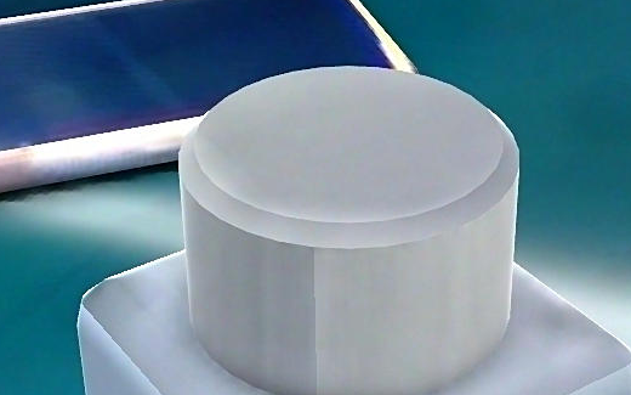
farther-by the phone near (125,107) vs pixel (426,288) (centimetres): 21.3
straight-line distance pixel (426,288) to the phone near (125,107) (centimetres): 22.4
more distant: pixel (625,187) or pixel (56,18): pixel (56,18)
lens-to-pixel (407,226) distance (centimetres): 16.1
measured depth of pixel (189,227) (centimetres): 17.4
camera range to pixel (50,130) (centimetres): 36.9
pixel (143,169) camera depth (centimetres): 37.4
